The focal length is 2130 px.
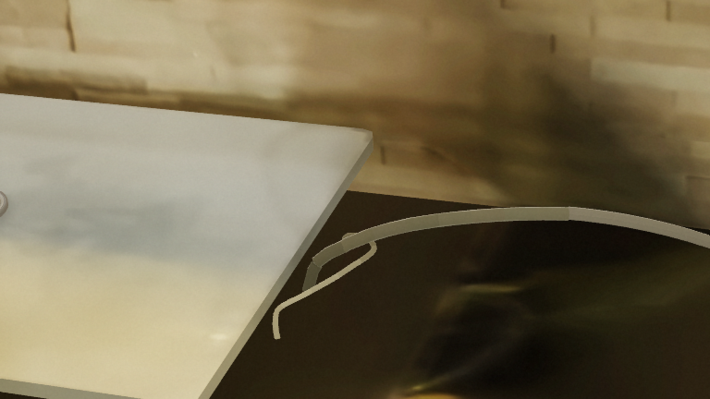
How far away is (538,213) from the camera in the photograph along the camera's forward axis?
7.975 feet

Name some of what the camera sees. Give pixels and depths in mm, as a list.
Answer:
- grey cable (341, 245): 2425 mm
- thin pale cable (373, 244): 2449 mm

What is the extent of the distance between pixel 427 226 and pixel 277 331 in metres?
0.22

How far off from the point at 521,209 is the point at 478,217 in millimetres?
51

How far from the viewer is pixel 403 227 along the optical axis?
7.942ft

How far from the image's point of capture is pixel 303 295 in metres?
2.36

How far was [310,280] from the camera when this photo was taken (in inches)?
95.79

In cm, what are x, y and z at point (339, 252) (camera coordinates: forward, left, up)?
(242.6, 1.7, -6.1)

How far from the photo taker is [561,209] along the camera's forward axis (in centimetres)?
243.7

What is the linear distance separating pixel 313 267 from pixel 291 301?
0.273 ft

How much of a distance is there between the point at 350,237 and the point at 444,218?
10.9 cm

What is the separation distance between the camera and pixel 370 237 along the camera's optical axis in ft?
7.95

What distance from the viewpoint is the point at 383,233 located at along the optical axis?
242.2cm

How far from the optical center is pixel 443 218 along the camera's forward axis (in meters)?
2.42

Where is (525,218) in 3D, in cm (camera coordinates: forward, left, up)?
(243.1, -19.5, -2.2)
